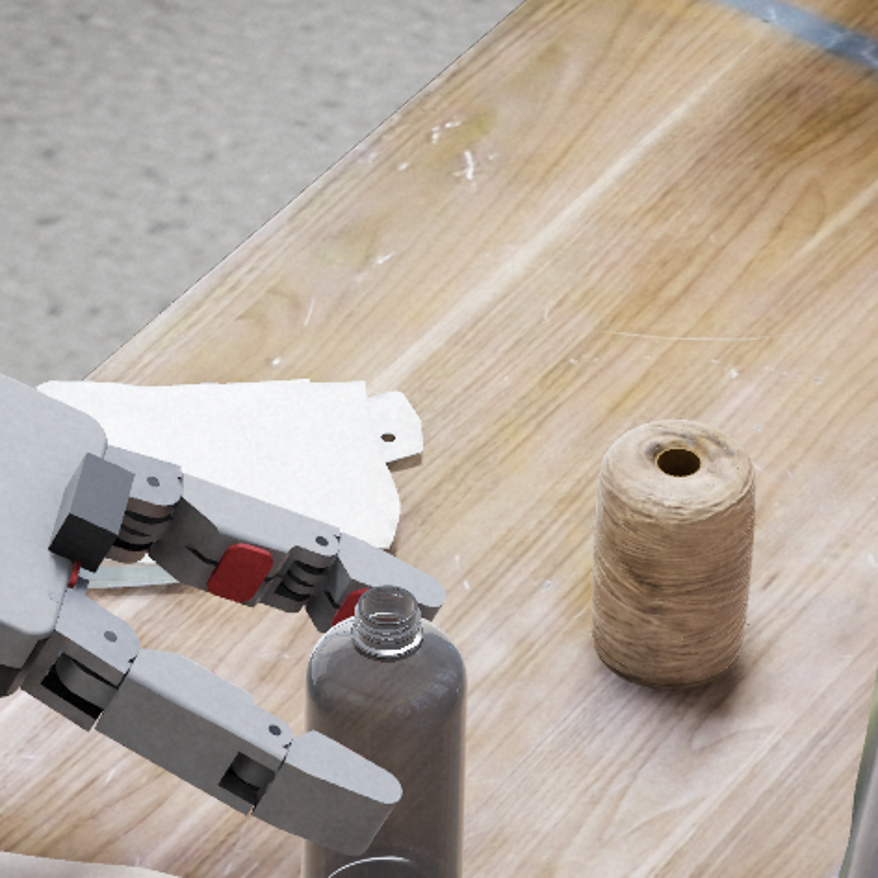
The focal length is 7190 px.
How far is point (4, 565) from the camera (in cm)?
291.3
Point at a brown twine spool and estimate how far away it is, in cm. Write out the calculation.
Position in the image: (641, 628)
Endpoints: (662, 688), (684, 419)
Apparent span = √((684 - 662)² + (688 - 419)²) = 270 px
Real span ≈ 12.0 cm
Distance = focal length × real span / apparent span = 7190 × 12.0 / 270 = 319.6 cm
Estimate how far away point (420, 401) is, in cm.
330.6
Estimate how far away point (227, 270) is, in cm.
337.7
